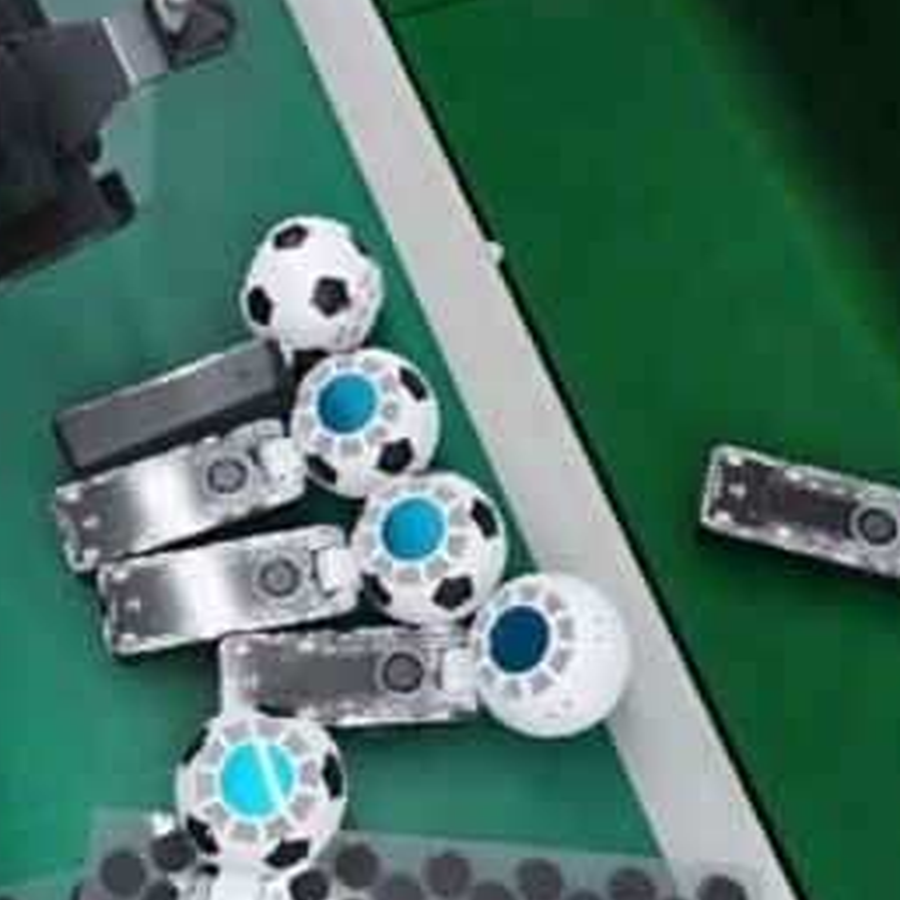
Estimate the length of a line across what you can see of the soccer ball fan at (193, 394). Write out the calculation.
Real span: about 15.7 cm
Opposite edges: (99, 476), (367, 245)
Span in pixels = sqrt((367 - 99)^2 + (476 - 245)^2) = 354 px
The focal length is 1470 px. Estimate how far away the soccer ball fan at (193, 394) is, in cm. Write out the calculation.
Depth = focal length * real span / span in pixels = 1470 * 15.7 / 354 = 65.2 cm
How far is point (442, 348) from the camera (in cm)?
70.7
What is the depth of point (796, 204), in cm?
74.9
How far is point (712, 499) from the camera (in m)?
0.650
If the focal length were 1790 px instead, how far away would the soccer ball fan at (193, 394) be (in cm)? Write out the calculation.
Depth = focal length * real span / span in pixels = 1790 * 15.7 / 354 = 79.4 cm
